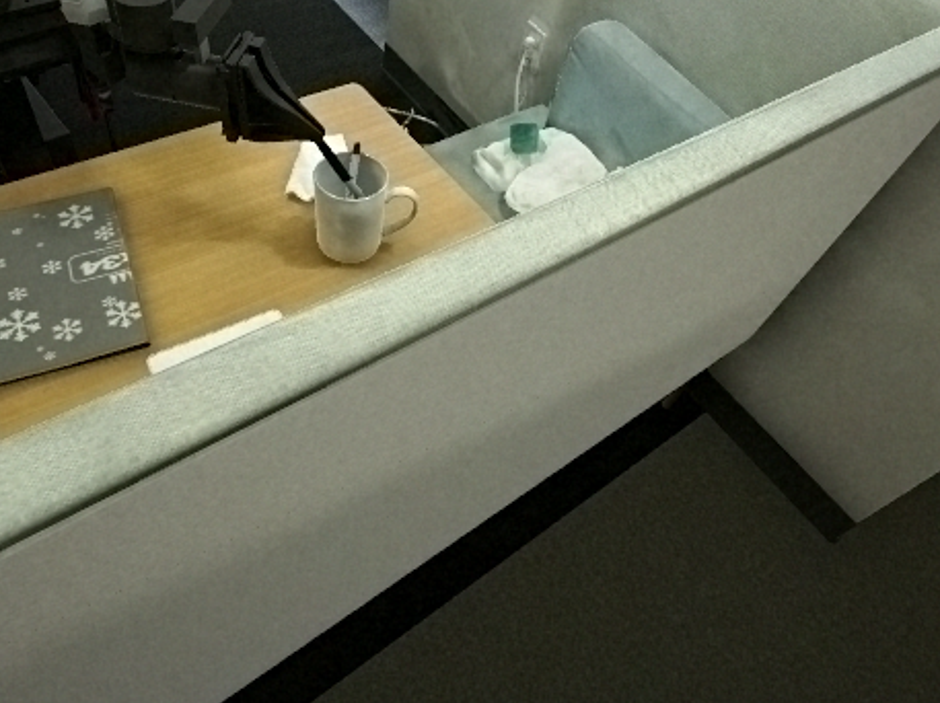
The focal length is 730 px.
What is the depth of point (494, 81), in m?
2.017
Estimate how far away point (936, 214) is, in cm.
120.7
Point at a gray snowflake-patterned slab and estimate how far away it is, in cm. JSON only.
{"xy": [54, 278], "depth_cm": 86.0}
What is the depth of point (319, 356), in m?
0.487
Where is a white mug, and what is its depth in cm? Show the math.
Location: (336, 231)
Opposite edges: (314, 210), (419, 202)
Apparent size = sqrt((419 - 314)**2 + (210 - 202)**2) = 105 px
Actual size ~ 12.8 cm
Distance from the camera = focal length * actual size / apparent size = 730 * 12.8 / 105 = 89.0 cm
